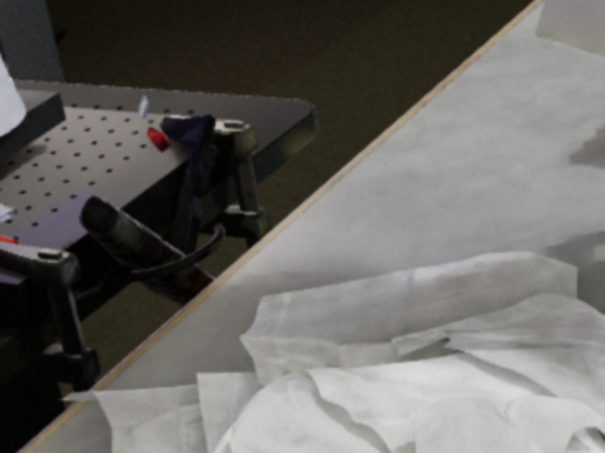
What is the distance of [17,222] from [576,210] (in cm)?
42.2

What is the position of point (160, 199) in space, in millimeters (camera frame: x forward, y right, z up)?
(1270, -110, 21)

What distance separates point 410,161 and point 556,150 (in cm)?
11.1

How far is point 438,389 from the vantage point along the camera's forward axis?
86.7 cm

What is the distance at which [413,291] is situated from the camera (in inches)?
38.50

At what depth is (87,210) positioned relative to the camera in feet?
3.735

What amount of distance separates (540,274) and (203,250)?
0.984ft

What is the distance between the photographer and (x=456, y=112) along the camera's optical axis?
1.311 m

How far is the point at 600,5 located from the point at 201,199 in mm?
502

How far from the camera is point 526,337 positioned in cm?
90.2

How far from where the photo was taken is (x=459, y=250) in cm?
108.3

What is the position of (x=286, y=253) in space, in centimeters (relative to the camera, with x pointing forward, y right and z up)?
(112.0, -1.1, -1.9)

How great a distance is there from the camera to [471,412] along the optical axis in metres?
0.807

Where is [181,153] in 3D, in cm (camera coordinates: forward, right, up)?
(131.2, -9.6, 5.8)

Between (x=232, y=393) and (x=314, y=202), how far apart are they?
318mm

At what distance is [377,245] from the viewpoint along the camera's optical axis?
3.640 feet

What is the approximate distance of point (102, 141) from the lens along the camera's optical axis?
4.472 ft
